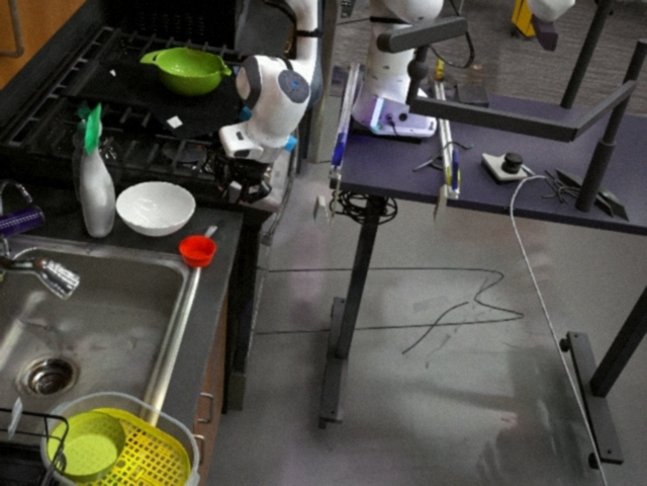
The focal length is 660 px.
Q: Straight-line distance, the red cup at (x=190, y=245) to the light green bowl at (x=207, y=77)?
A: approximately 0.53 metres
Q: Of the white spray bottle at (x=93, y=177) and the yellow container at (x=152, y=431), which sits deeper in the scene?
A: the white spray bottle
Q: I wonder if the red cup at (x=190, y=245) is further away from the camera than the translucent tub at (x=191, y=452). (yes/no)
A: yes
